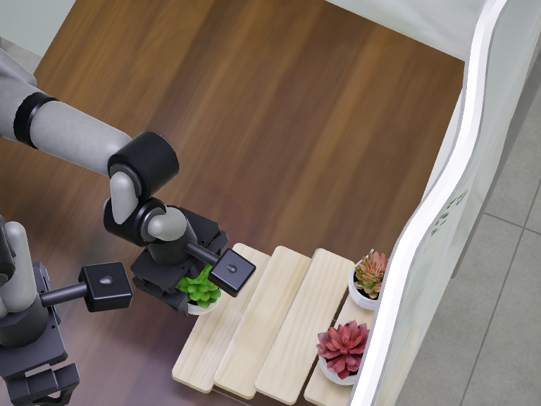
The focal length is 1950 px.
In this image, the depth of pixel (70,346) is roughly 2.46 meters.
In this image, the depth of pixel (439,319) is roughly 3.31 meters.
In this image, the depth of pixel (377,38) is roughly 2.68 meters.
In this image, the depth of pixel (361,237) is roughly 2.55 meters.
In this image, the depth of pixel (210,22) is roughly 2.67 meters.
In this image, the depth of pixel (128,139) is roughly 2.21 meters.
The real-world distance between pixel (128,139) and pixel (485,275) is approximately 1.28 meters.
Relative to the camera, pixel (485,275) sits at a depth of 3.35 meters.
